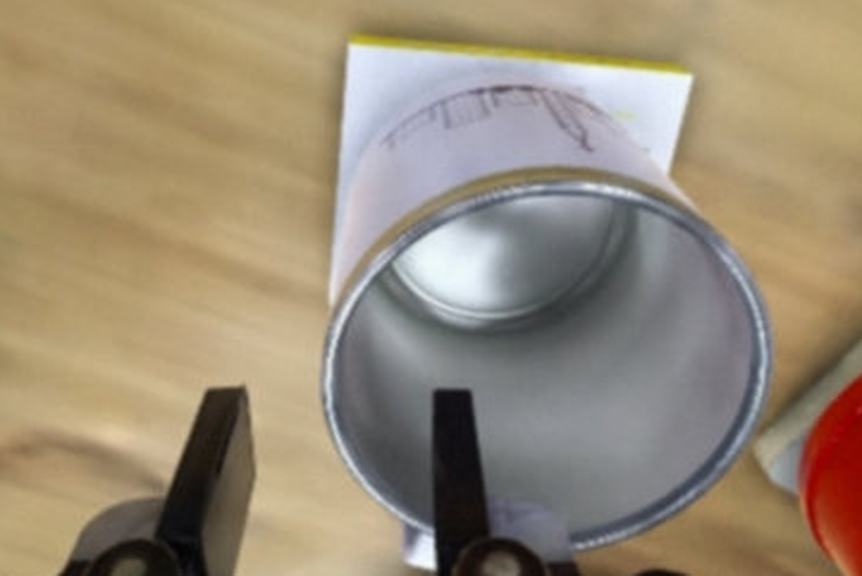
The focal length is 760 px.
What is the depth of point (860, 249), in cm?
25.9
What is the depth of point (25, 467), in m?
0.298
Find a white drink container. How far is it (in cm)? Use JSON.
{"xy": [536, 213], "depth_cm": 23.1}
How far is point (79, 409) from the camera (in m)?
0.286
